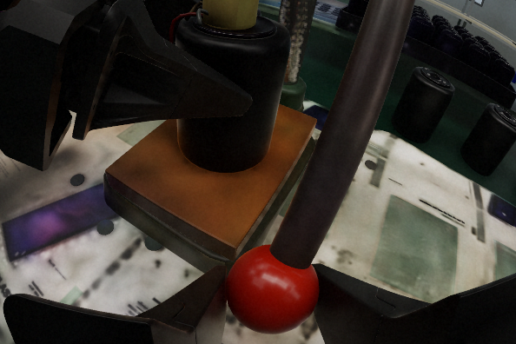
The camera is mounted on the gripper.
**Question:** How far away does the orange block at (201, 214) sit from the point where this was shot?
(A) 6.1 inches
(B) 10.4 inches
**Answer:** (A) 6.1 inches

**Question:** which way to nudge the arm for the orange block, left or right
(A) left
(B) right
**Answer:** (A) left

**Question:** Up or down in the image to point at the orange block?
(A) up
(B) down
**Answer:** (A) up

